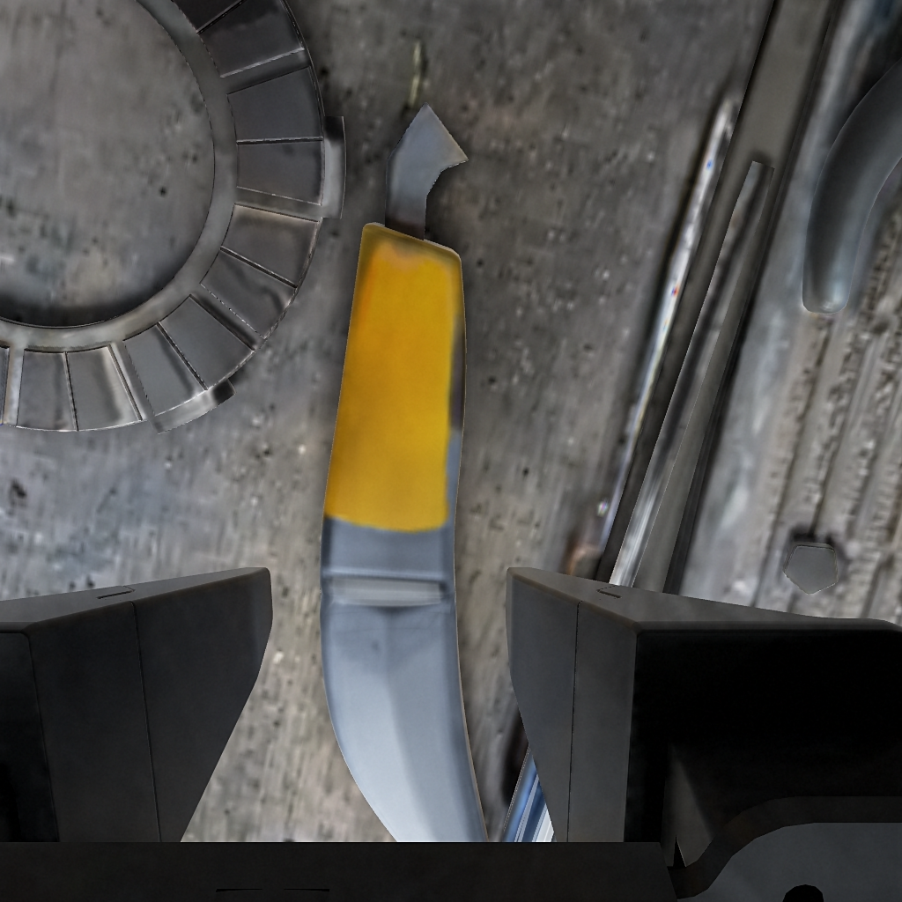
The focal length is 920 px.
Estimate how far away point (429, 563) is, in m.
0.16
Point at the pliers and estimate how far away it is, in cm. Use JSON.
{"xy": [829, 254], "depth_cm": 14.9}
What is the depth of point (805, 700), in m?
0.09
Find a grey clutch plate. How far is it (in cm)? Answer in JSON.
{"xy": [159, 373], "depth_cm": 16.1}
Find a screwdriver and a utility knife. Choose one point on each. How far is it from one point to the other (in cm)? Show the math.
Screwdriver: at (629, 558), depth ≈ 16.8 cm
Utility knife: at (415, 661), depth ≈ 16.5 cm
Difference in the image plane ≈ 4.3 cm
Depth difference = 16.8 − 16.5 = 0.3 cm
Total distance = √(difference in the image plane² + depth difference²) = √(4.3² + 0.3²) = 4.3 cm
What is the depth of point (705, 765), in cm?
7.9
